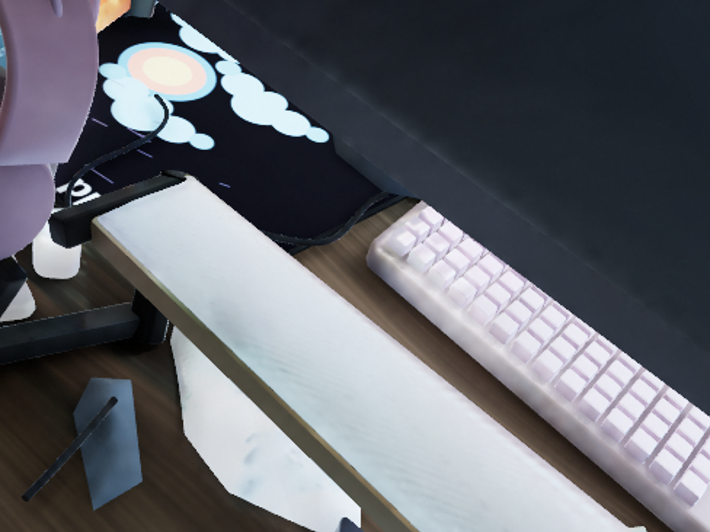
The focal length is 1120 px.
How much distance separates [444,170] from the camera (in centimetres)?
49.8

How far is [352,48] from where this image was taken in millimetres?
464

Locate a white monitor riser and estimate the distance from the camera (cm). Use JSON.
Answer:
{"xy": [400, 464], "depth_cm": 47.5}

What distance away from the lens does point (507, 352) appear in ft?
2.110

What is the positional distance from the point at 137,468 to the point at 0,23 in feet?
0.723

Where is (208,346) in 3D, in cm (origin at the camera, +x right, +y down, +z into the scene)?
(-6.6, 3.6, 50.3)

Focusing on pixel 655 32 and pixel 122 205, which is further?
pixel 122 205

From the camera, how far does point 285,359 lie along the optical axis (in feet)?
1.643

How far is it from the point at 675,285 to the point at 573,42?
0.311ft

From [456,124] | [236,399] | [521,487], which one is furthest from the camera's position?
[236,399]

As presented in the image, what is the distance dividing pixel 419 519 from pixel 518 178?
0.473 ft

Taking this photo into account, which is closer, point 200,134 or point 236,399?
point 236,399

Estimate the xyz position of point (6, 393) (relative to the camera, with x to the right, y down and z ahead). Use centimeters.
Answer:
(-17.3, 6.3, 55.0)

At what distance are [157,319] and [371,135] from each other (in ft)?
0.519

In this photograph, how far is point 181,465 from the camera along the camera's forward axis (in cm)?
54.8

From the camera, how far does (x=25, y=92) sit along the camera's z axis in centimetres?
44.6

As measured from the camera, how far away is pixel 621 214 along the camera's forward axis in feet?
1.354

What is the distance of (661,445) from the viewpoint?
622 mm
